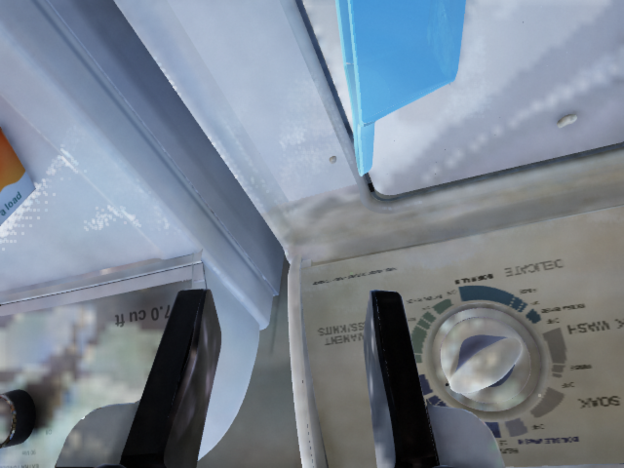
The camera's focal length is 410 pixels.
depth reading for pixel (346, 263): 12 inches
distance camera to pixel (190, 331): 3 inches
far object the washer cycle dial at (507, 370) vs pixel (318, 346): pixel (318, 346)
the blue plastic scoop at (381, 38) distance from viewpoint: 6 inches
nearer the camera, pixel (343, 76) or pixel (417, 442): pixel (417, 442)
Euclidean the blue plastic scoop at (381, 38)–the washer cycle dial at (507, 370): 7 inches
